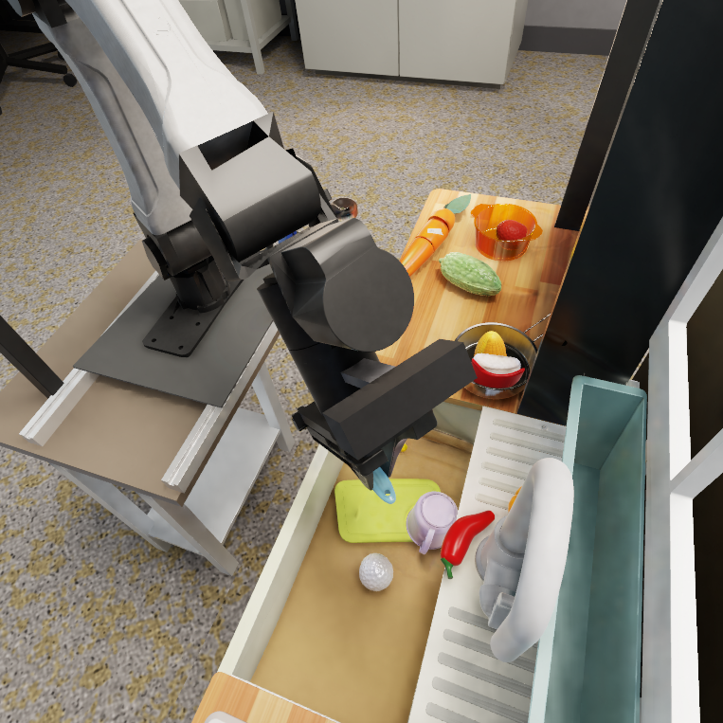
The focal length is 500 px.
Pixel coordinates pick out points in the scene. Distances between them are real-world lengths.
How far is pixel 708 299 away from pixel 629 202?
0.34m

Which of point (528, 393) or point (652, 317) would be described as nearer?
point (652, 317)

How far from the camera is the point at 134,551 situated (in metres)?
1.02

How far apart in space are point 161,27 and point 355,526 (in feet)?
1.57

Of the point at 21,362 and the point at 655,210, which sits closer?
the point at 655,210

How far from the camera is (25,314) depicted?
4.844ft

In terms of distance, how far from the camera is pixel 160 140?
0.32 metres

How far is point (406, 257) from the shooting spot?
67.4 centimetres

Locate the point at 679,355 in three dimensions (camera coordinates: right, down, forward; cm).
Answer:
(22.1, -0.4, 34.5)

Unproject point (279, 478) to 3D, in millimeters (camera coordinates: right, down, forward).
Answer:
(-181, 258, 1093)

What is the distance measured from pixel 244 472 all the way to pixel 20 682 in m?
0.52

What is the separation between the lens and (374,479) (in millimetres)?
442

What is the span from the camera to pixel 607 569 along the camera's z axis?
0.35 metres

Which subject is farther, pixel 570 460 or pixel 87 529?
pixel 87 529

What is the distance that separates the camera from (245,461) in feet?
3.31

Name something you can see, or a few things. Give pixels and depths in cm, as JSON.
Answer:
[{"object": "tap spout", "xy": [544, 533], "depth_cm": 24.8}, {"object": "clear amber pot", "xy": [494, 216], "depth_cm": 72.0}, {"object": "spatula", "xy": [379, 487], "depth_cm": 43.7}]

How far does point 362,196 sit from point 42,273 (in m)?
1.07

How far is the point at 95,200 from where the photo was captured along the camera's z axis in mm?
1821
